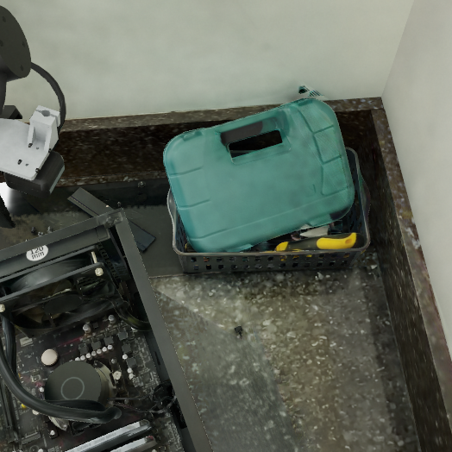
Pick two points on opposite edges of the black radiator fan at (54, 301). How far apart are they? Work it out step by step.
True span: about 12.9 cm
Edge pixels: (7, 319), (116, 280)
Span in pixels = sqrt((116 - 7)^2 + (319 - 280)^2) = 116 px
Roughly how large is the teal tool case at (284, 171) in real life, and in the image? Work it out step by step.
True span: about 23.8 cm
Edge pixels: (175, 203), (346, 154)
Span in pixels = sqrt((346 - 175)^2 + (203 - 154)^2) = 178 px
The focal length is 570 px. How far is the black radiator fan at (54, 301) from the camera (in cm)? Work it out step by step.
Distance = focal length * true span / span in pixels = 570 * 12.9 / 116 = 63.4 cm
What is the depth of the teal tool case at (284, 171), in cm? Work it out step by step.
Distance = focal length * true span / span in pixels = 570 * 23.8 / 178 = 76.2 cm
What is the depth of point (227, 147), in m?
0.743
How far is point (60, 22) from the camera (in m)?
0.643
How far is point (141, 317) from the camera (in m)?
0.763
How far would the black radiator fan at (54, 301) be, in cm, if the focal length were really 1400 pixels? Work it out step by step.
Distance = focal length * true span / span in pixels = 1400 * 12.9 / 116 = 155.7 cm
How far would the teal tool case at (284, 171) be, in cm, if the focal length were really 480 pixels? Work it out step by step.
Distance = focal length * true span / span in pixels = 480 * 23.8 / 178 = 64.2 cm
